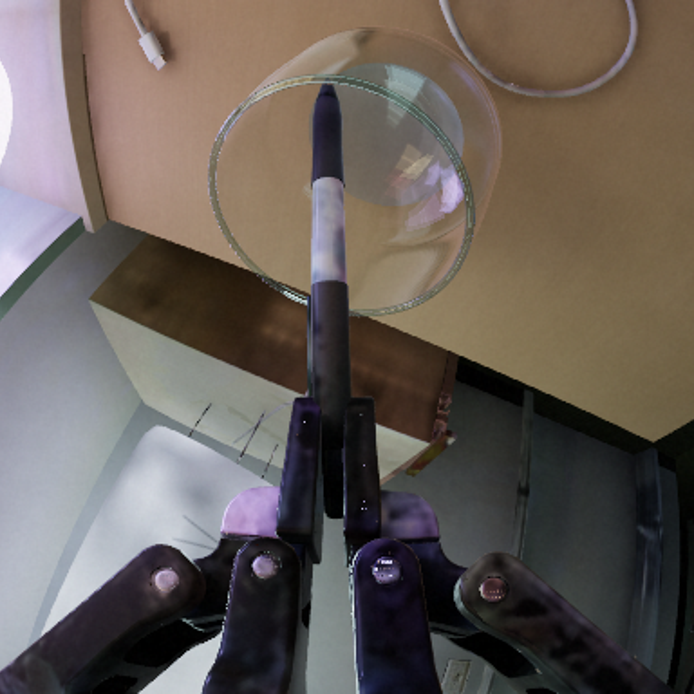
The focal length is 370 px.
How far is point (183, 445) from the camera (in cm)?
42.0
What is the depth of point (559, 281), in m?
0.19
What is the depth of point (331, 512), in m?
0.08
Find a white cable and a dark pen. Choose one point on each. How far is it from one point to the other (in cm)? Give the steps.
White cable: pixel (581, 89), depth ≈ 10.6 cm
Dark pen: pixel (320, 365), depth ≈ 8.7 cm
Difference across the image ≈ 15.5 cm
Depth difference = 10.6 - 8.7 = 1.9 cm
Total distance = sqrt(difference across the image^2 + depth difference^2) = sqrt(15.5^2 + 1.9^2) = 15.6 cm
